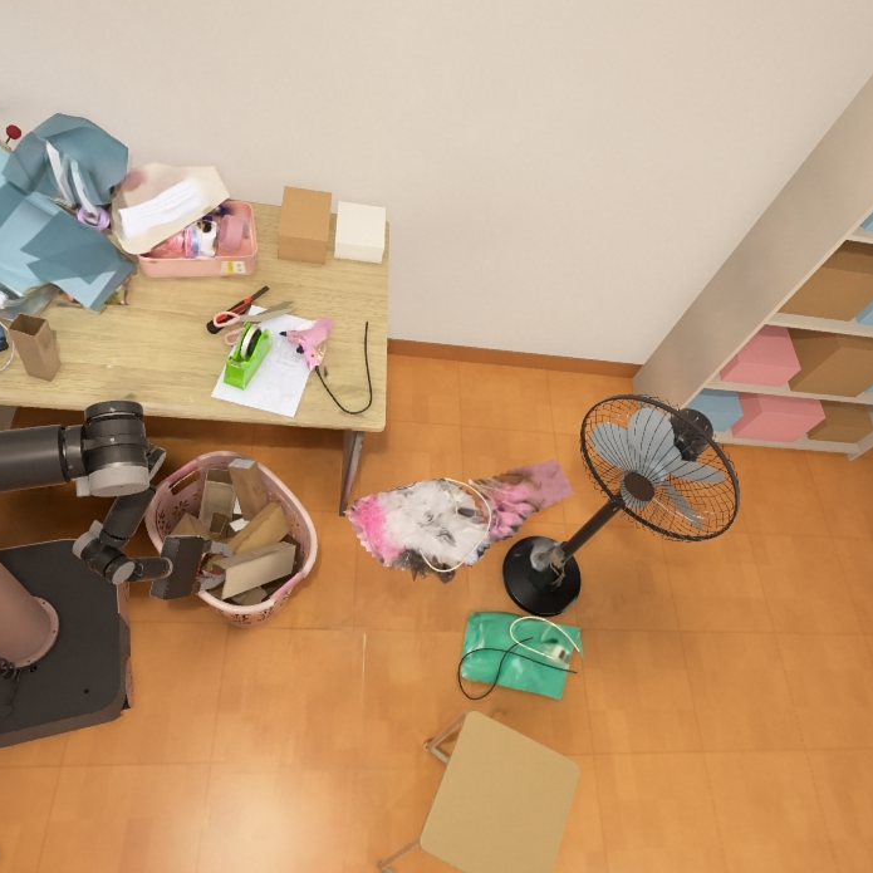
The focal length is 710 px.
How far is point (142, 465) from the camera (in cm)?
122.5
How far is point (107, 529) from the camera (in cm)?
148.4
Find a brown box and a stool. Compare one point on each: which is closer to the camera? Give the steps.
Brown box: pixel (305, 246), depth ≈ 209.6 cm
Stool: pixel (514, 798), depth ≈ 179.4 cm
Compare the depths: 179.4 < 209.6
Answer: stool
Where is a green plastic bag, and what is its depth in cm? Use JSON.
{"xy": [490, 656], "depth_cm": 239.3}
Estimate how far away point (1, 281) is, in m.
1.73
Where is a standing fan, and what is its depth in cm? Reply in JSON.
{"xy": [539, 593], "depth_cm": 253.8}
